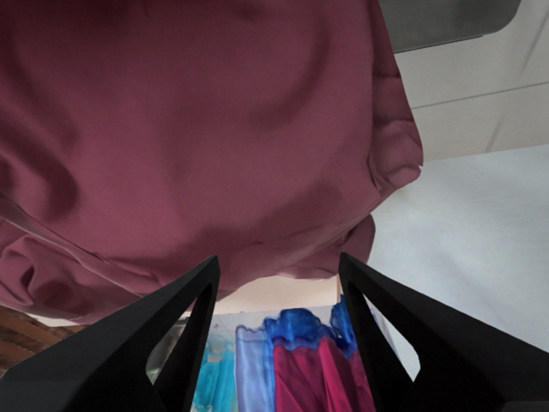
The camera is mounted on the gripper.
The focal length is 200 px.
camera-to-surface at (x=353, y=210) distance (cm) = 16.7
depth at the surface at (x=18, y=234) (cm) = 23.9
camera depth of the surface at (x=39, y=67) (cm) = 11.1
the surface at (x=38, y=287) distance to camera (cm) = 26.7
